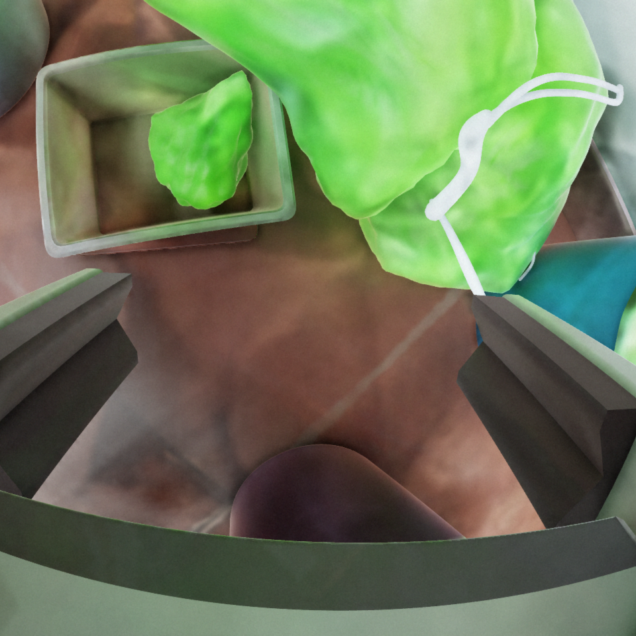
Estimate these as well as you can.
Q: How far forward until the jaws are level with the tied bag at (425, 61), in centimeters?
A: 15.0 cm along the approach axis.
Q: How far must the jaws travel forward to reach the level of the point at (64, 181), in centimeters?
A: 22.4 cm.
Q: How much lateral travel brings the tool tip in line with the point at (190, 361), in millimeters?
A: About 125 mm left, I think.
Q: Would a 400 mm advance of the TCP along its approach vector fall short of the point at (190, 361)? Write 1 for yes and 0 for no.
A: 0
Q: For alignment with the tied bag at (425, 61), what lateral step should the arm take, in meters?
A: Should be 0.069 m right.
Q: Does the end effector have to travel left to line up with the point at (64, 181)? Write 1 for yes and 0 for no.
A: 1
